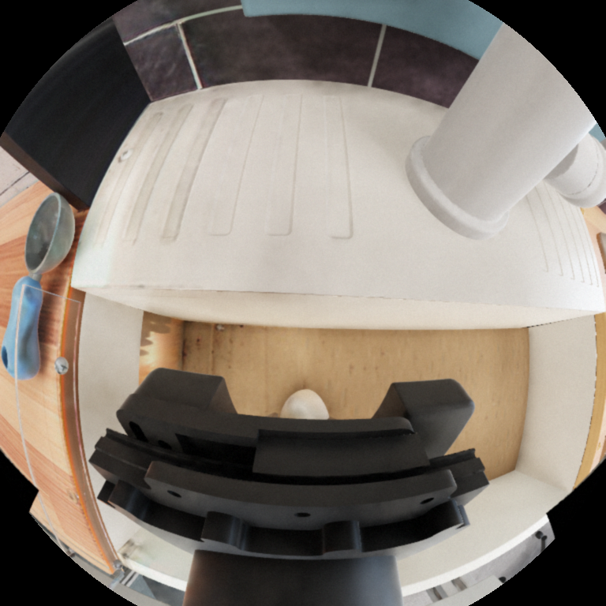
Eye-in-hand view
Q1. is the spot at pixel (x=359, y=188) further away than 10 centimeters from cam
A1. No.

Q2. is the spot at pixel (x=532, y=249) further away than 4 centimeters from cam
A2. Yes.

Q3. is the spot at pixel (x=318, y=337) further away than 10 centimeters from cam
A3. Yes.

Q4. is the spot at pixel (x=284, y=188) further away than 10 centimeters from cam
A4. No.

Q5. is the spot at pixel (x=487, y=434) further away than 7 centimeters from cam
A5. Yes.

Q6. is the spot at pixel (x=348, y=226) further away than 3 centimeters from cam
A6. Yes.

